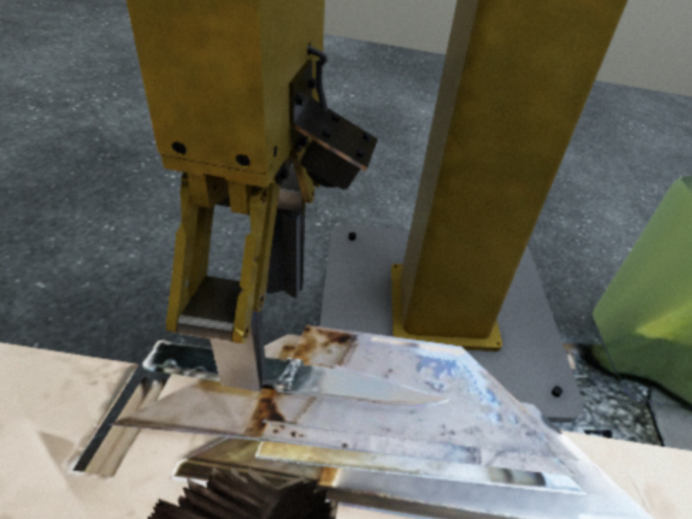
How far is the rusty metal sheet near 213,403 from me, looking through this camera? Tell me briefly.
Looking through the camera, the rusty metal sheet near 213,403 is about 34.0 centimeters away.

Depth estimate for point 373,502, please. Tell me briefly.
Seen from the camera, point 373,502 lies at a depth of 29.8 centimeters.

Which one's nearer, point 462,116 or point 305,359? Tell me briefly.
Out of point 462,116 and point 305,359, closest to the camera is point 305,359.

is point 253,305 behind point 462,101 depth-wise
no

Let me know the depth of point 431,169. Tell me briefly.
Point 431,169 sits 68.2 centimeters from the camera.

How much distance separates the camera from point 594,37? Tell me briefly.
Along the camera's viewing axis, point 594,37 is 47.6 centimeters out.

